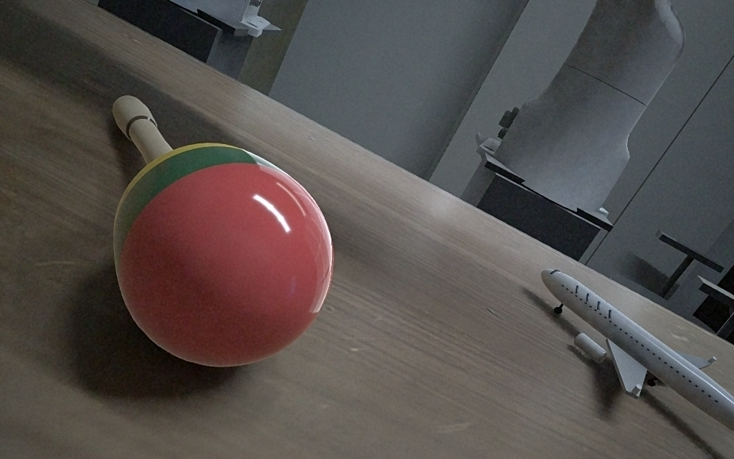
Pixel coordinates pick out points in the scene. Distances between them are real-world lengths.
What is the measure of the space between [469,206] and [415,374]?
0.888 feet

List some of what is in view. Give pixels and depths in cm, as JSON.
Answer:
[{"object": "colourful toy maraca", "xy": [238, 219], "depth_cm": 12.9}, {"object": "white toy airplane", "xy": [673, 365], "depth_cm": 27.4}]

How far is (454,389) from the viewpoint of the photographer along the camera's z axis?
0.21m

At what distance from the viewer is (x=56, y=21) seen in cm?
37.4

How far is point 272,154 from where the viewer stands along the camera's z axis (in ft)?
1.12

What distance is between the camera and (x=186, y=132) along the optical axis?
12.07 inches

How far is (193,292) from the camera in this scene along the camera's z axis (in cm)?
12.6

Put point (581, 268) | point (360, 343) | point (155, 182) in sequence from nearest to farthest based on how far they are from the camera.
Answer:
point (155, 182)
point (360, 343)
point (581, 268)

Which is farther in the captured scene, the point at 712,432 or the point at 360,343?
the point at 712,432

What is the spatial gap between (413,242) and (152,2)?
497 mm

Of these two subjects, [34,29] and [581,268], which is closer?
[34,29]

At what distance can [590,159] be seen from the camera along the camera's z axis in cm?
65.1

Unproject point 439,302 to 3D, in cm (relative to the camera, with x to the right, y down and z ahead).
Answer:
(3.4, 3.4, 26.6)

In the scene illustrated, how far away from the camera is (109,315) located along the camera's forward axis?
6.15 inches

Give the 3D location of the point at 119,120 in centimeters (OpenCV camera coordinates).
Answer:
(-11.2, -4.9, 25.4)

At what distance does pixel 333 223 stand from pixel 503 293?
0.344 feet

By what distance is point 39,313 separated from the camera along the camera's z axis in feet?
0.48

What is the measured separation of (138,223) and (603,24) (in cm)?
62.7
